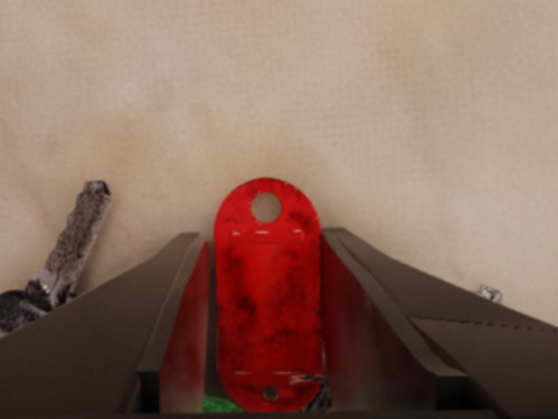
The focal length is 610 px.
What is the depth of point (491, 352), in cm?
6.4
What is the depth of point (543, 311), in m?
0.13
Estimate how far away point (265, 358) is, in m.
0.13
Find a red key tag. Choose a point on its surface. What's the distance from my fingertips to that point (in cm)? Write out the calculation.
Where the fingertips would meet: at (264, 297), depth ≈ 13.2 cm
Red key tag: at (287, 287), depth ≈ 12.6 cm
Forward = object depth − fingertip depth = 12.6 − 13.2 = -0.6 cm
Right of the fingertips ≈ 0.4 cm
Down from the fingertips ≈ -0.4 cm
Straight-line distance = √(forward² + right² + down²) = √((-0.6)² + 0.4² + (-0.4)²) = 0.8 cm
